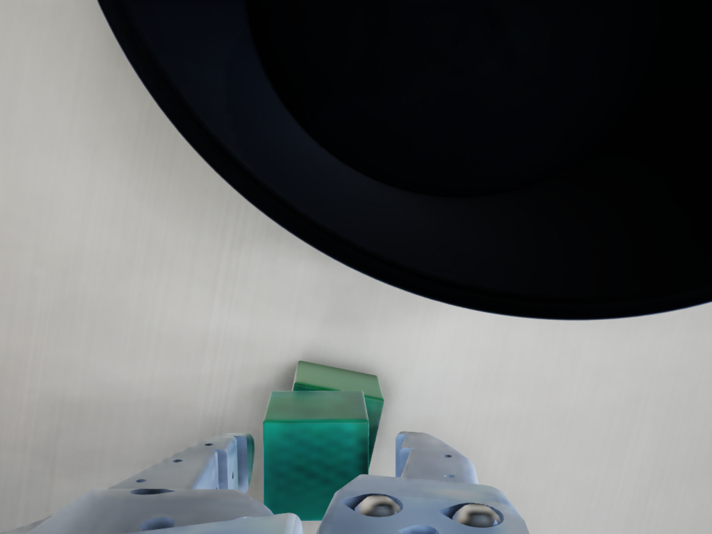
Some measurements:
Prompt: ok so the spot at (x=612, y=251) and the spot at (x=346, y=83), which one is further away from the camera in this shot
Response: the spot at (x=346, y=83)

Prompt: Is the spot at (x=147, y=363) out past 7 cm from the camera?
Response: yep

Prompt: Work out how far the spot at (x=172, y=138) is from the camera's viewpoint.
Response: 16.7 cm

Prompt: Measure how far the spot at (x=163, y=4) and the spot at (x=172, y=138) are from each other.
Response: 7.0 cm

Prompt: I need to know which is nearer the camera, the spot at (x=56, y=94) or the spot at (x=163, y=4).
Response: the spot at (x=163, y=4)

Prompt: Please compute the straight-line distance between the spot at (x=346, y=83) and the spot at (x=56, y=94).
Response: 6.8 cm

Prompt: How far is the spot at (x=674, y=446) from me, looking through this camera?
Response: 18.1 cm

